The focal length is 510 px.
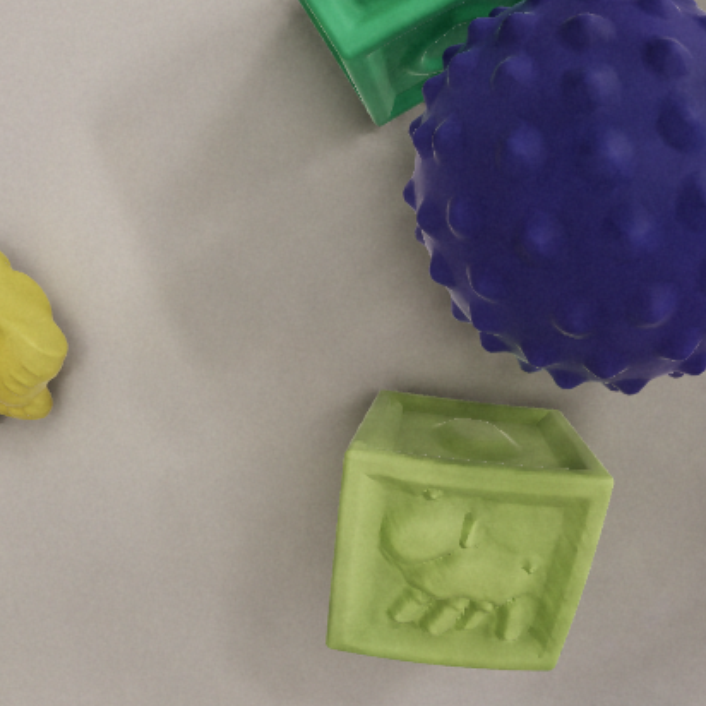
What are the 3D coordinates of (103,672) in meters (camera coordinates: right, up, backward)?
(-0.123, -0.164, -0.203)

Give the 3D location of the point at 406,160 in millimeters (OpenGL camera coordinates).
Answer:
(15, 55, -139)

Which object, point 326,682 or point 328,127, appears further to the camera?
point 326,682

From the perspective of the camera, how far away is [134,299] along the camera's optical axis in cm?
16.2

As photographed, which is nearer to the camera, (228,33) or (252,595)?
(228,33)

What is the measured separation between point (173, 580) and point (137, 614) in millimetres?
33

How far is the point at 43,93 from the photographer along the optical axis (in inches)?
6.22

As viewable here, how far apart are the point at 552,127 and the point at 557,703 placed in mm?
209

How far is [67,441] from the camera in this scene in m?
0.179

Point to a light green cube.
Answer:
(485, 583)

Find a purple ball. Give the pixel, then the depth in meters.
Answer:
[605, 149], 0.055 meters

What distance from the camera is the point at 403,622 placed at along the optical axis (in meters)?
0.106

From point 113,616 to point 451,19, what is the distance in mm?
250

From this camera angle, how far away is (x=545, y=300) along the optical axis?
0.237ft

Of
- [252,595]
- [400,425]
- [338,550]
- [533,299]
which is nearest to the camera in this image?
[533,299]

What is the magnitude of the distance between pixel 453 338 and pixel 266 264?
0.196 feet

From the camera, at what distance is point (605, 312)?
6.8cm

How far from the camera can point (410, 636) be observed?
10.8 centimetres

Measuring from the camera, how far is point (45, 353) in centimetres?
14.7
